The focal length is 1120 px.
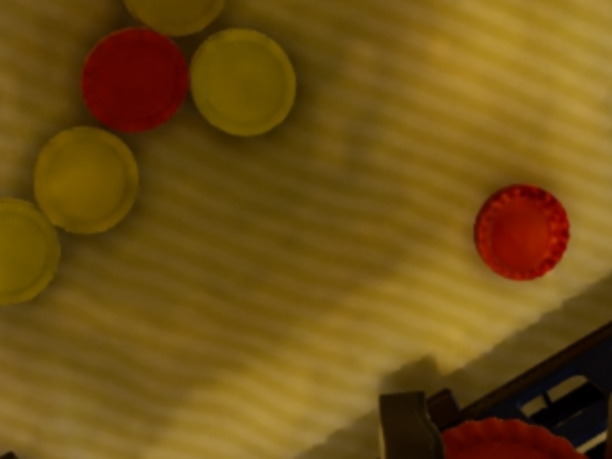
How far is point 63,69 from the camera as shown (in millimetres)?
337

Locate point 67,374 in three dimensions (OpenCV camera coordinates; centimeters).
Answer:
(-7.7, 4.7, 36.1)

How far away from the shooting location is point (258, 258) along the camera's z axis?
36.2cm

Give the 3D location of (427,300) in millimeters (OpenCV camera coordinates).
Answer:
(41, 24, 374)

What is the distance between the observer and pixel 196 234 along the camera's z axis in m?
0.357

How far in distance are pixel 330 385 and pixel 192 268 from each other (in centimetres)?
6.3

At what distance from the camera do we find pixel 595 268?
1.283 feet

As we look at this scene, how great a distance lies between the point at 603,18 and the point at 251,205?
0.129m

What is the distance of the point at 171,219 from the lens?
0.355 meters

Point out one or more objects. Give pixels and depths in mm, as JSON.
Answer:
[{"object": "red chip", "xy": [508, 234], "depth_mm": 368}]

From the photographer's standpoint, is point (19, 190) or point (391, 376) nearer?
point (19, 190)

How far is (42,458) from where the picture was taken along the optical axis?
370 mm

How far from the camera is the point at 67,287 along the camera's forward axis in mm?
352

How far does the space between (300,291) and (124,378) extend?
0.064 metres

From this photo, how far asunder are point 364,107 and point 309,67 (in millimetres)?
22

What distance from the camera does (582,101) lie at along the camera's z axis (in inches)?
14.62
